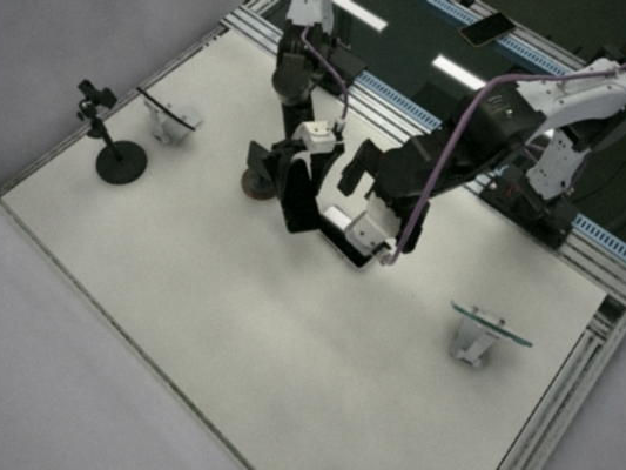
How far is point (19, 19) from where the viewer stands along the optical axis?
2.771ft

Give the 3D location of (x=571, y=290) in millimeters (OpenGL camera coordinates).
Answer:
(532, -115, -958)

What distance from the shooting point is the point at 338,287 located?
94.6 centimetres

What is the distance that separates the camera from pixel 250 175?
103.6 centimetres

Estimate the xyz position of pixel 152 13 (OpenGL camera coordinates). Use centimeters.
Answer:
(-37.6, 51.7, -106.7)

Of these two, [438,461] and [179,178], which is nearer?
[438,461]

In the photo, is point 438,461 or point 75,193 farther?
point 75,193

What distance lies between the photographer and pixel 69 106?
41.14 inches

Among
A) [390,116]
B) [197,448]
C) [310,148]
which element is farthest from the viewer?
[390,116]

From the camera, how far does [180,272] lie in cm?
94.9

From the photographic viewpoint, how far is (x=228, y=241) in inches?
38.63

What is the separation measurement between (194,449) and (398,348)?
0.451 m

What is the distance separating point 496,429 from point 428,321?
223 millimetres

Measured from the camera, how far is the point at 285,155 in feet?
2.469

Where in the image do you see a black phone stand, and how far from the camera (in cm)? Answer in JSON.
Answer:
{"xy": [126, 154], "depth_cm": 104.1}

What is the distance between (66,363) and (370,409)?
1.910 ft

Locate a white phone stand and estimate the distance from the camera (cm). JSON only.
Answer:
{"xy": [478, 335], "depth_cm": 90.5}

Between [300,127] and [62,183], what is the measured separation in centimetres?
62.1

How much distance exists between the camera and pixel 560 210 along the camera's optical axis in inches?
40.38
